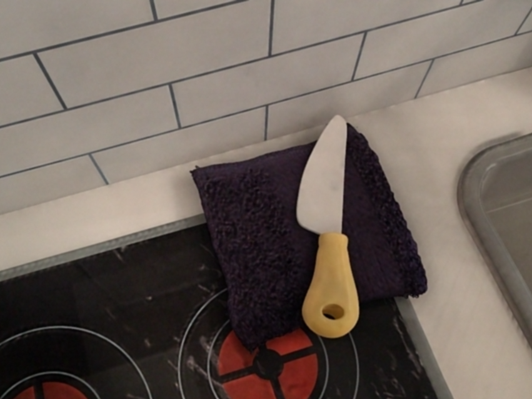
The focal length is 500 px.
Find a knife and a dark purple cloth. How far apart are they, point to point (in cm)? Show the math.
Knife: pixel (327, 193), depth ~ 26.9 cm
Dark purple cloth: pixel (267, 227), depth ~ 26.4 cm
Offset across the image ~ 3.8 cm
Depth offset = 26.9 - 26.4 = 0.5 cm
Straight-line distance = sqrt(offset across the image**2 + depth offset**2) = sqrt(3.8**2 + 0.5**2) = 3.8 cm
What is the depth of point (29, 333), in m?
0.260
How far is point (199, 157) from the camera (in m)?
0.302
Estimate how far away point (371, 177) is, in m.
0.275
